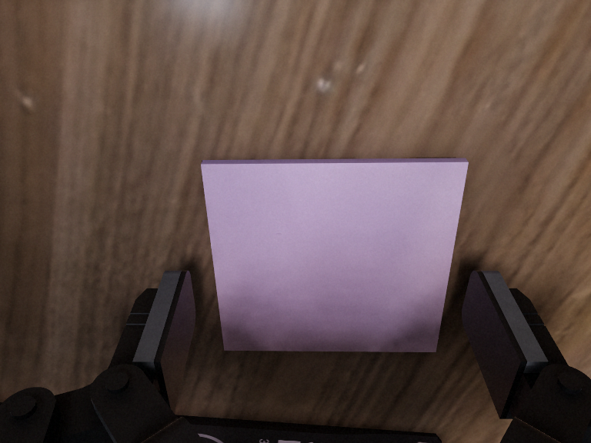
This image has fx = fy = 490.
Question: depth from camera for the purple sticky note
Report lengths in mm.
Answer: 159 mm

Question: Quick check: width of the purple sticky note? Report lengths in mm.
Answer: 77 mm

